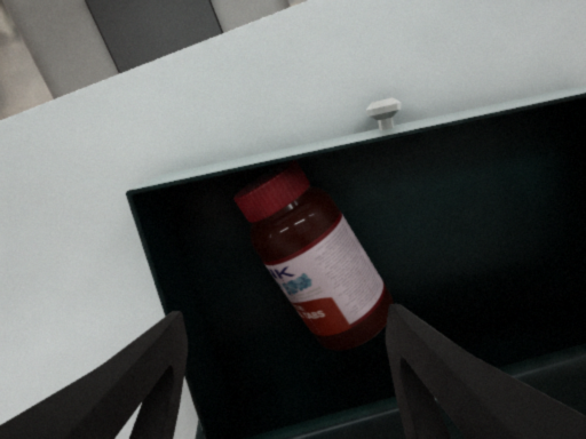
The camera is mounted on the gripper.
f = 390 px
(1) the depth at the spot at pixel (x=290, y=32), in cm? A rough figure will do. Tell me briefly.
Solution: It's about 20 centimetres away.
(2) What's the range from the camera to the spot at pixel (x=585, y=95), in cm? A rough figure will do. Tell me briefly.
Solution: It's roughly 16 centimetres from the lens.
(3) Tell me the distance between the spot at pixel (x=356, y=262) and the spot at pixel (x=290, y=32). In cm, please. A rough figure will do. Tell me briefly.
Solution: 12 centimetres or so.
